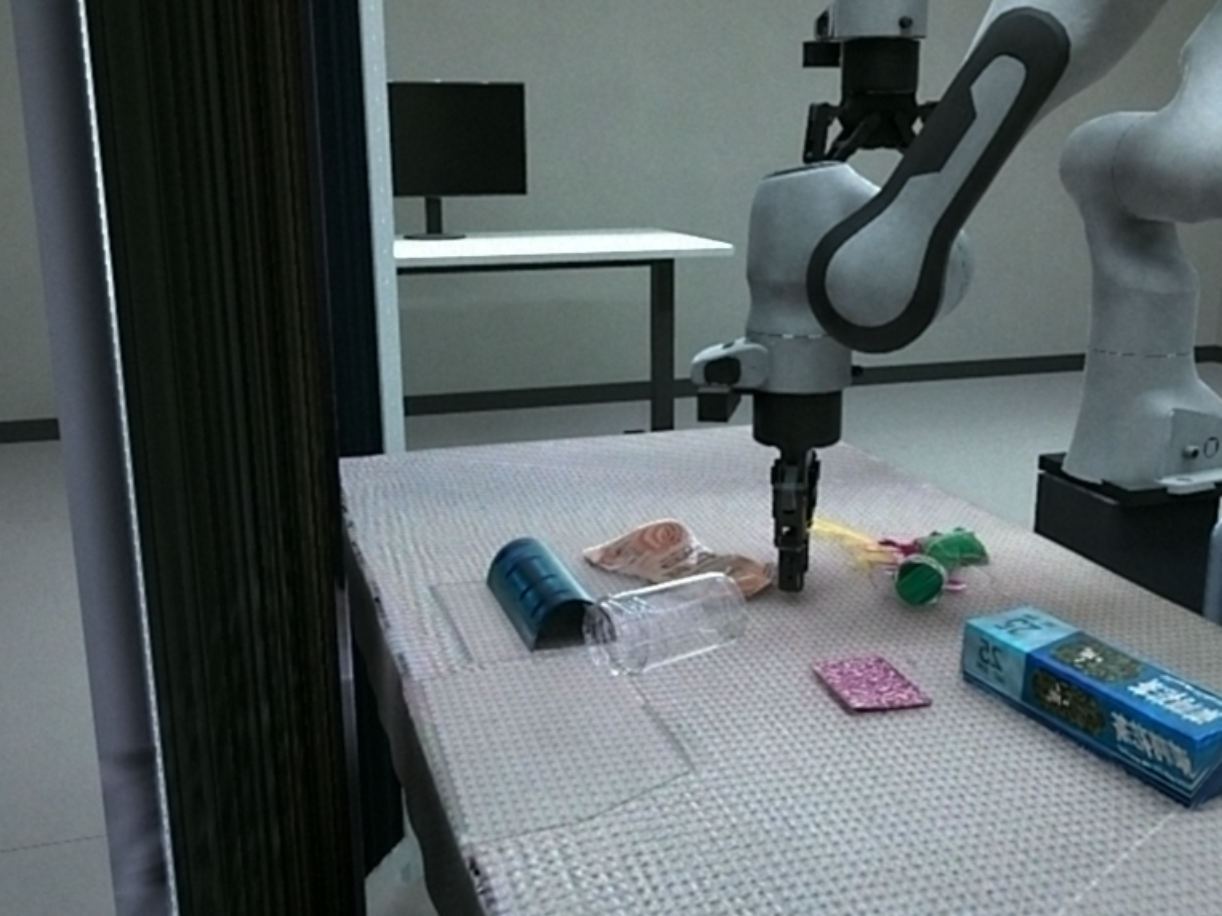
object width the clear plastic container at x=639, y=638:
6 cm
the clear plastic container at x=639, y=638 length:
12 cm
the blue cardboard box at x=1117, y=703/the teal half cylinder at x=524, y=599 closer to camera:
the blue cardboard box
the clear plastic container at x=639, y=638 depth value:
99 cm
